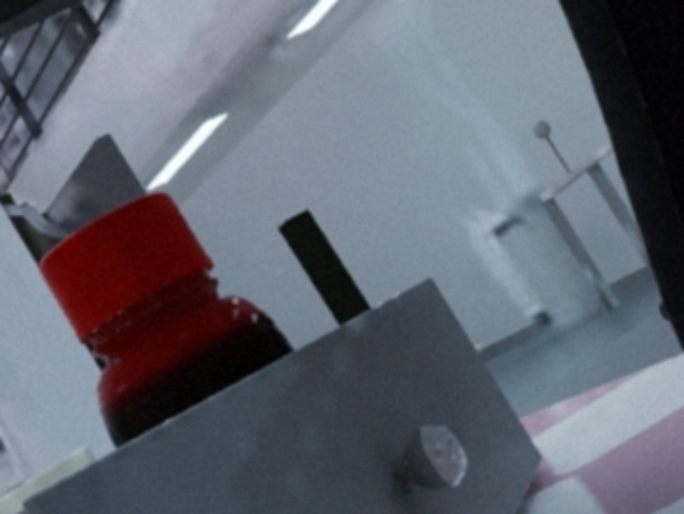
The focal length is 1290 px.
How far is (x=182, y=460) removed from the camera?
18.7cm

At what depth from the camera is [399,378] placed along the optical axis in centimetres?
29.5

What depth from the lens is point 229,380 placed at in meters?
0.250

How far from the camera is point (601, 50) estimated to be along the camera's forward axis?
3.279 feet

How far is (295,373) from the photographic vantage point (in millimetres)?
243

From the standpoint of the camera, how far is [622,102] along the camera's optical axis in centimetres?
100.2

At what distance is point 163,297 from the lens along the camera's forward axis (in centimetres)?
25.7

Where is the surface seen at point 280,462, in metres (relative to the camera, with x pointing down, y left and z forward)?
(0.034, 0.010, 0.216)

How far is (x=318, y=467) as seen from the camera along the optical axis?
228 mm

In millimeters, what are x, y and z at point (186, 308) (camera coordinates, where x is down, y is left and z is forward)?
(10, 31, 259)

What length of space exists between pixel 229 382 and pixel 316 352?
20 millimetres

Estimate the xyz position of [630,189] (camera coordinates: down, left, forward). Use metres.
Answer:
(-0.053, -0.227, 1.019)

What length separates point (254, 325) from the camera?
0.850ft
